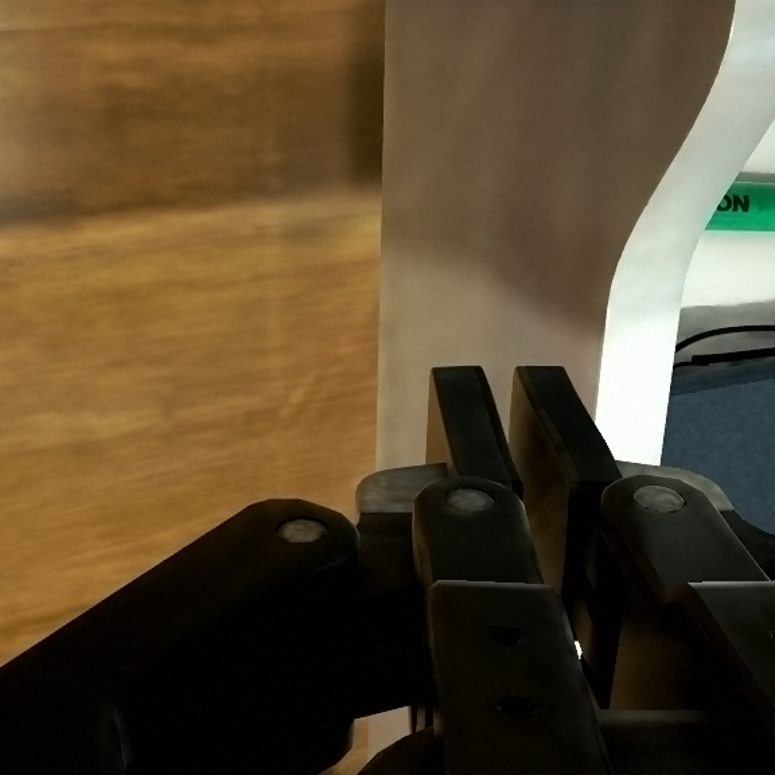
What's the hand-relative offset to pixel [549, 197] in meters? Reply in plain English.
Answer:
I'd say 0.016 m right, 0.021 m up and 0.051 m forward.
Estimate the distance between the camera and pixel [440, 202]. Give it in meters. Reply in plain English.
Answer:
About 0.241 m from the camera.
I'm trying to aim at pixel [521, 133] — tell me the sideways and up/down shift. Give it in meters. Reply in plain English.
Answer:
I'd say 0.012 m right and 0.030 m up.
For the hand to aim right at pixel [440, 202], up or down according to its camera? Reply in plain English.
Answer:
Move up in the image.
How far forward is pixel [521, 133], measured from the fingertips along where the gripper points in meters? Reply in plain English.
Answer:
About 0.060 m, forward only.
